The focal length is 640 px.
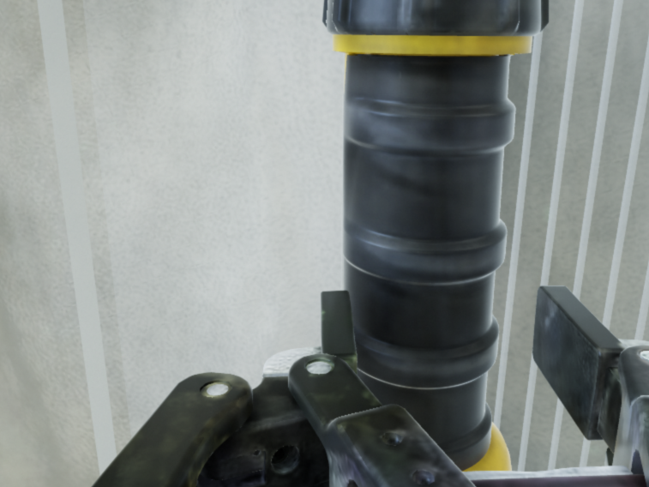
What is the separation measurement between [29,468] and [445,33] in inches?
10.82

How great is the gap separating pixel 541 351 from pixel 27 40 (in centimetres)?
21.0

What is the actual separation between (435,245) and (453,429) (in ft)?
0.174

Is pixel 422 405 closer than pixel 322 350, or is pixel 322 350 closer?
pixel 322 350

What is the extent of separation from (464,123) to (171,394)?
0.085 metres

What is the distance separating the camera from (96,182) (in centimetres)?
25.4

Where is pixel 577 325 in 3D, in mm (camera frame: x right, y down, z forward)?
(56, 18, 140)

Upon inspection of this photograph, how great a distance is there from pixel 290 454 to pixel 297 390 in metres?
0.015

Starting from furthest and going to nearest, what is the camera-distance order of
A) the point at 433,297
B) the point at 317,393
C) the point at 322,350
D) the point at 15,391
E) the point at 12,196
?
the point at 15,391, the point at 12,196, the point at 433,297, the point at 322,350, the point at 317,393

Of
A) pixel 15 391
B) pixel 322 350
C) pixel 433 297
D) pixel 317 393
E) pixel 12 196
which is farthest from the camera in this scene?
pixel 15 391

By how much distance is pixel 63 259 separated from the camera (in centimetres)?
25.8

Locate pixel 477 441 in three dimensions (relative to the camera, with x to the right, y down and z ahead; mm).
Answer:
(42, 54, 177)

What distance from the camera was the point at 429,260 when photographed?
0.507ft

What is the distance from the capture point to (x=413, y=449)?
0.295 feet

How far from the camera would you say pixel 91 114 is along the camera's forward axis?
0.251m

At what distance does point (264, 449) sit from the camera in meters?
0.115

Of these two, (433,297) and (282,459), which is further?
(433,297)

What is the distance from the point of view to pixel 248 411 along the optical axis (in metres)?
0.114

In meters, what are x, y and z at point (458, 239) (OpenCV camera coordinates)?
(0.033, -0.001, 0.156)

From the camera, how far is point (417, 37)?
13.7cm

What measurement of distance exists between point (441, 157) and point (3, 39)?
18.2cm

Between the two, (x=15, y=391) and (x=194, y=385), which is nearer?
(x=194, y=385)

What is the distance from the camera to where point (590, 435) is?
0.136m
